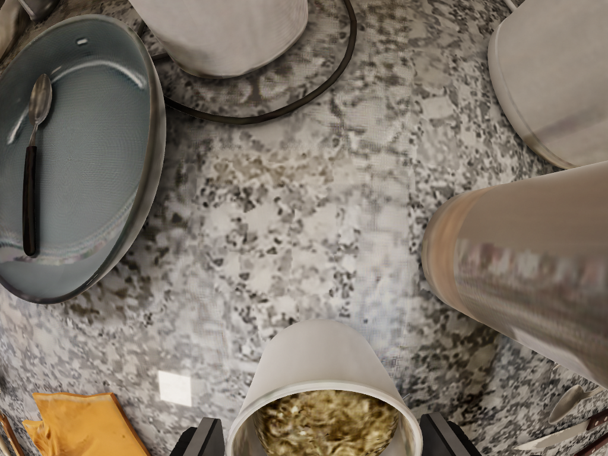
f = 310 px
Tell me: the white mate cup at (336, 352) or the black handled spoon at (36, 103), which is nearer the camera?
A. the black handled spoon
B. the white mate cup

B

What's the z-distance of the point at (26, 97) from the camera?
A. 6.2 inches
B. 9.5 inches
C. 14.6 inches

A

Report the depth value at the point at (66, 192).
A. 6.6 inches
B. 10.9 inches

A

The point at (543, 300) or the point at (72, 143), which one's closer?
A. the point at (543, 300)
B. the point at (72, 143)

A

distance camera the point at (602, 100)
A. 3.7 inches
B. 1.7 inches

A

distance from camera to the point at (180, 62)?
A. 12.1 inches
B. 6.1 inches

B

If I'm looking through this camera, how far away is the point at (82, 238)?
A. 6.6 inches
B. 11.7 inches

A

